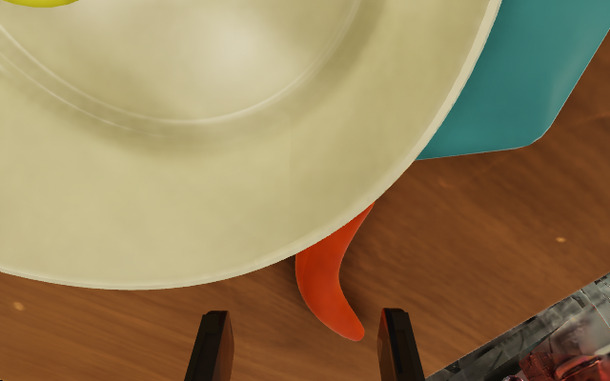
**How far is pixel (561,116) from where the picture was taken?
[A] 12.1 centimeters [B] 21.4 centimeters [C] 6.8 centimeters**
[A]

**Who is nearer to the camera, pixel (344,228) or pixel (343,307)?
[A] pixel (343,307) [B] pixel (344,228)**
[B]

**From this vantage point, how far off is pixel (47,47)?
[A] 24.3 centimeters [B] 10.8 centimeters [C] 16.2 centimeters**
[B]

**Camera-to-pixel (261,185) range?
[A] 31.4 centimeters [B] 9.7 centimeters [C] 17.5 centimeters [D] 5.4 centimeters**
[B]

**is pixel (130,179) closer than 7.5 centimeters to the camera
[A] No [B] Yes**
[A]

**Please compute the straight-line distance between pixel (344,228) and pixel (47,47).
[A] 14.5 centimeters [B] 21.9 centimeters [C] 6.3 centimeters [D] 9.6 centimeters**
[D]

